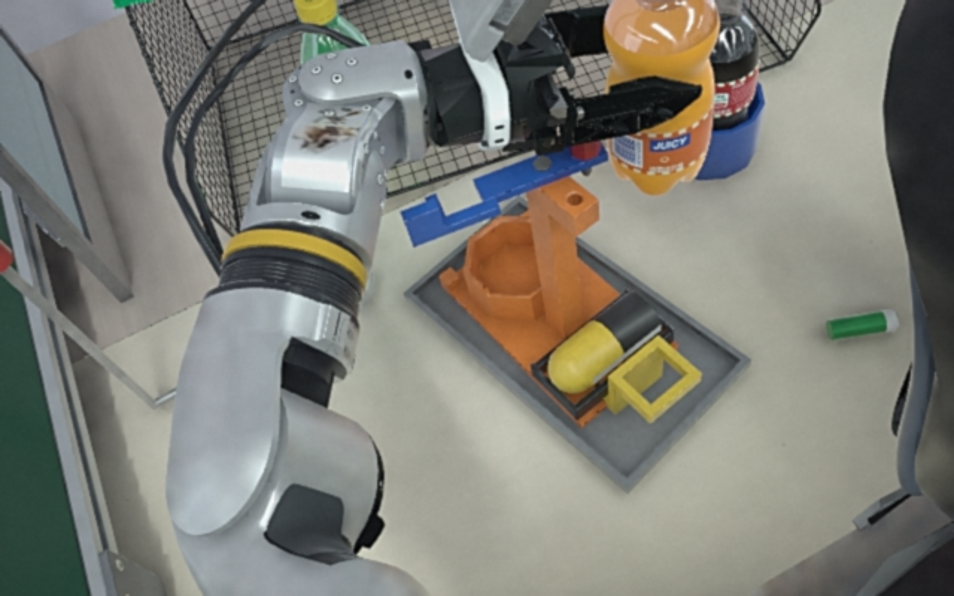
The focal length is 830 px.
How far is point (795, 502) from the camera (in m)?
0.519
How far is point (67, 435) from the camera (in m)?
0.540
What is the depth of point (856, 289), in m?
0.593
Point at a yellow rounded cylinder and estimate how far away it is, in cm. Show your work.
Pixel: (573, 355)
Edges: (554, 383), (612, 335)
Size in pixels = sqrt((612 - 554)^2 + (383 - 335)^2) = 75 px
Real size ≈ 5.0 cm
Depth = focal length * real size / size in pixels = 830 * 5.0 / 75 = 55.3 cm
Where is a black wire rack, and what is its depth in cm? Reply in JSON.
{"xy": [137, 32], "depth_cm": 58.9}
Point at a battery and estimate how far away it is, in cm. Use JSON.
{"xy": [841, 333], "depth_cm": 56.4}
